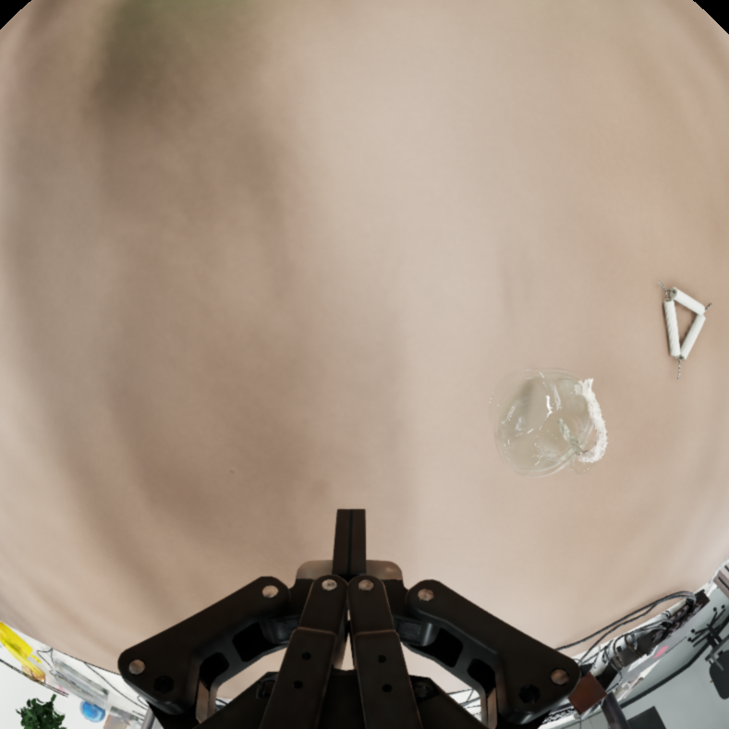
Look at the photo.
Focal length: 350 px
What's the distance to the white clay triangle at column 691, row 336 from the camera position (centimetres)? 23.3 cm
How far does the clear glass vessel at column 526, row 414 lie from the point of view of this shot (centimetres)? 19.6 cm
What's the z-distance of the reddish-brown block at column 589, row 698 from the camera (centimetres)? 31.2 cm
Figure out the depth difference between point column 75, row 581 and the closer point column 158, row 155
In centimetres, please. 11.0 cm
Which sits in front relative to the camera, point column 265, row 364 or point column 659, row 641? point column 265, row 364
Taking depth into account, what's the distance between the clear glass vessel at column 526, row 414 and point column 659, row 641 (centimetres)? 72.5 cm
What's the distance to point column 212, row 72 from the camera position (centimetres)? 18.2 cm
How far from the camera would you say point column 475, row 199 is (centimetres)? 21.5 cm
